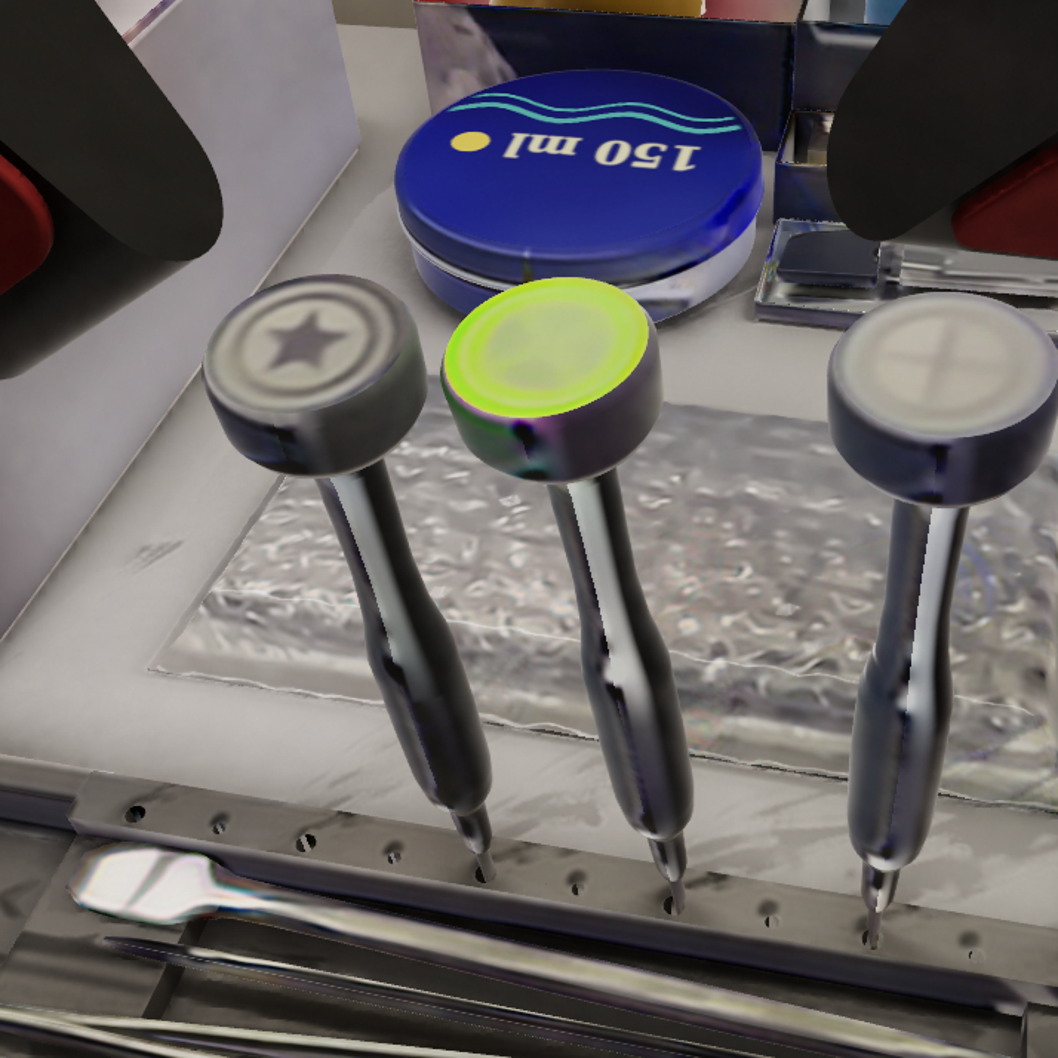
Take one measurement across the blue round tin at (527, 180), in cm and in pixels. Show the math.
Physical size ≈ 9.3 cm
Edges: (394, 180), (764, 180)
Apparent size = 764 − 394 = 370 px
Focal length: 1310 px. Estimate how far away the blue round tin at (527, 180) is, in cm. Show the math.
Distance = focal length × physical size / apparent size = 1310 × 9.3 / 370 = 32.9 cm
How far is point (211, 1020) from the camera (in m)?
0.202
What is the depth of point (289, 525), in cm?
26.3
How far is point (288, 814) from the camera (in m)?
0.214
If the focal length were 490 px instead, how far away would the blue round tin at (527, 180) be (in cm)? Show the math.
Distance = focal length × physical size / apparent size = 490 × 9.3 / 370 = 12.3 cm
